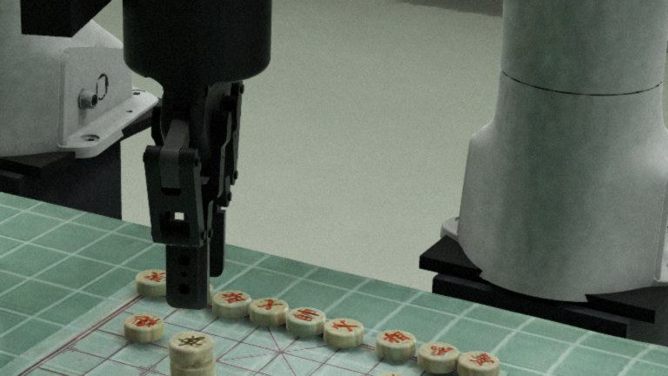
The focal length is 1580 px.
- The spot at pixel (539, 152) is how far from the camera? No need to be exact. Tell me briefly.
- The spot at pixel (539, 152) has a depth from the camera of 1.04m.
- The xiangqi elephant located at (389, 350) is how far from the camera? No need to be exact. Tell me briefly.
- The xiangqi elephant located at (389, 350) has a depth from the camera of 0.96m.
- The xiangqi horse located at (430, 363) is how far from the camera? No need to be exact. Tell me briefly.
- The xiangqi horse located at (430, 363) has a depth from the camera of 0.95m.
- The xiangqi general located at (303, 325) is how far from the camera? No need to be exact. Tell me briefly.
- The xiangqi general located at (303, 325) has a depth from the camera of 0.98m.
